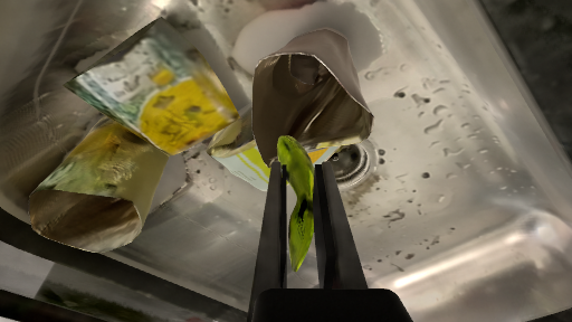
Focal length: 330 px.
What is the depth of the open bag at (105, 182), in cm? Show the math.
True size ~ 10.5 cm
Edges: (64, 244), (137, 135)
Size in the image = sqrt((137 - 64)**2 + (244 - 135)**2) = 131 px
Distance from the camera = focal length * true size / size in the image = 330 * 10.5 / 131 = 26.5 cm
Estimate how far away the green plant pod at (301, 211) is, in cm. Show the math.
True size ~ 5.8 cm
Edges: (292, 136), (306, 253)
Size in the image = sqrt((306 - 292)**2 + (253 - 136)**2) = 118 px
Distance from the camera = focal length * true size / size in the image = 330 * 5.8 / 118 = 16.2 cm
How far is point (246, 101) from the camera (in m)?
0.307
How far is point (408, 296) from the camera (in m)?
0.500
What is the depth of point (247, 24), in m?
0.257
